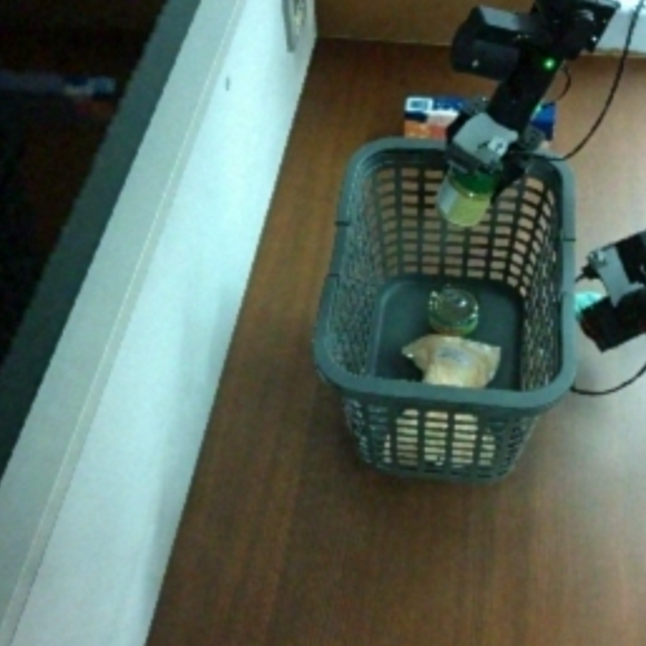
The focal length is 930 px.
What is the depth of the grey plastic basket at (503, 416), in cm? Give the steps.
True span ≈ 30.4 cm
Edges: (319, 297), (575, 323)
Span in pixels = √((575 − 319)² + (323 − 297)²) = 257 px
Depth = focal length × true span ÷ span in pixels = 930 × 30.4 ÷ 257 = 110.0 cm
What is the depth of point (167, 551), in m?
1.223
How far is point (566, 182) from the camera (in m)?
1.220
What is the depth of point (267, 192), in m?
1.602
